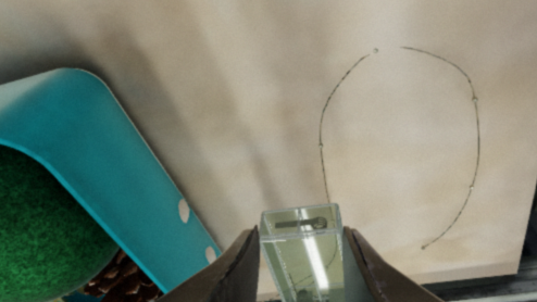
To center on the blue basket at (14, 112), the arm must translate left.
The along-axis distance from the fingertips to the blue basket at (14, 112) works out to 0.6in.
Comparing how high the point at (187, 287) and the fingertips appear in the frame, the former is lower.
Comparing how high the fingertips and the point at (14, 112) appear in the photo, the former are lower.
